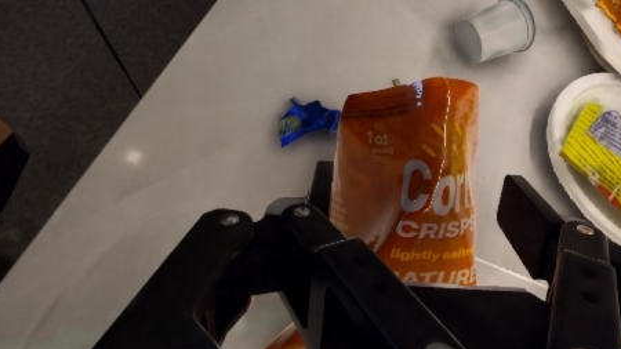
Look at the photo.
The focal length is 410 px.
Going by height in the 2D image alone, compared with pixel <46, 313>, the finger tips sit higher.
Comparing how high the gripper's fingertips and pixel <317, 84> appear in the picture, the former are lower.
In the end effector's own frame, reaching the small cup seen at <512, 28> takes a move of 9.8 cm right, 5.0 cm up and 16.3 cm forward.
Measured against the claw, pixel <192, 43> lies left.
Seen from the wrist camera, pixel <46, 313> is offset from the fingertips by 18.5 cm left.
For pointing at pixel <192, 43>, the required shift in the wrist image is up.
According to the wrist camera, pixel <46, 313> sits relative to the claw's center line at 8.3 cm down.
